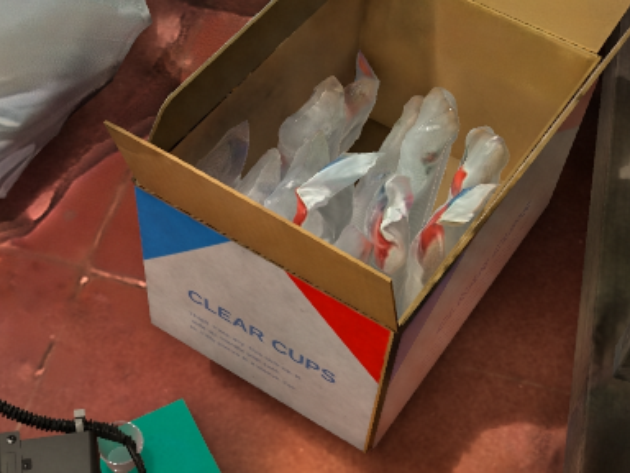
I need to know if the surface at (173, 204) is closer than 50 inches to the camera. Yep
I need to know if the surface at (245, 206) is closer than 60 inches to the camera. Yep
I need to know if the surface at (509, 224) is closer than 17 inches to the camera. Nope
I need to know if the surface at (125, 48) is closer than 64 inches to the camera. Yep
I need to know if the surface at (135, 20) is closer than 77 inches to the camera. Yep
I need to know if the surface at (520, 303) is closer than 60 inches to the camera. Yep
